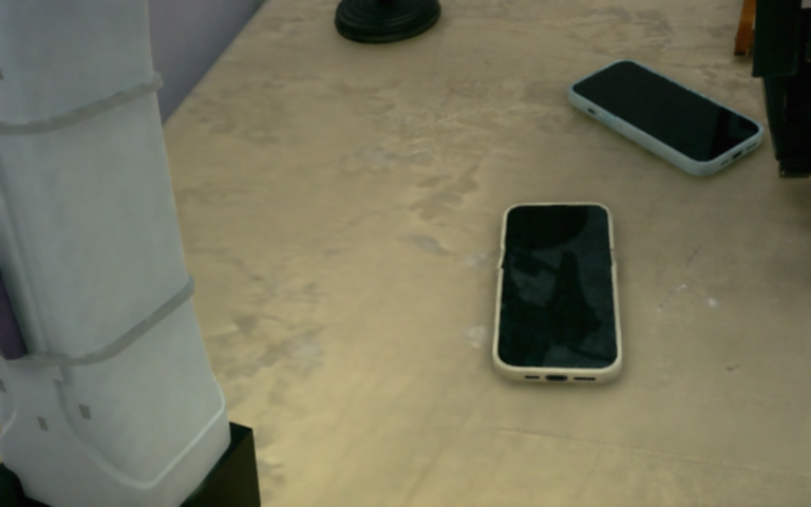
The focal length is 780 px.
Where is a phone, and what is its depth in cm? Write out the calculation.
Pixel: (546, 252)
Edges: (497, 292), (617, 292)
Apparent span = 617 − 497 = 120 px
Real span ≈ 7.5 cm
Depth = focal length × real span ÷ apparent span = 780 × 7.5 ÷ 120 = 48.8 cm
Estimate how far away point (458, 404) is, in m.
0.458
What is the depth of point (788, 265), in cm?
50.7
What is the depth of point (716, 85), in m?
0.667
